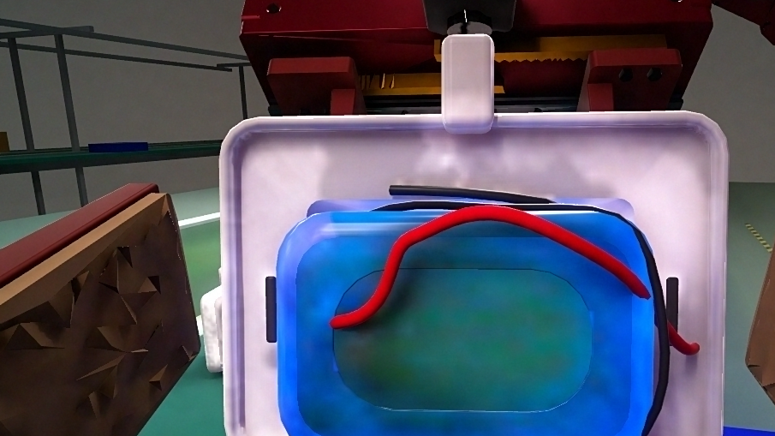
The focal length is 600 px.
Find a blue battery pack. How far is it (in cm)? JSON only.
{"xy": [373, 307], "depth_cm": 8.5}
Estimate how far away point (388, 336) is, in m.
0.089
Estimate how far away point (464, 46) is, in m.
0.101
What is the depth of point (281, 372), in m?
0.091
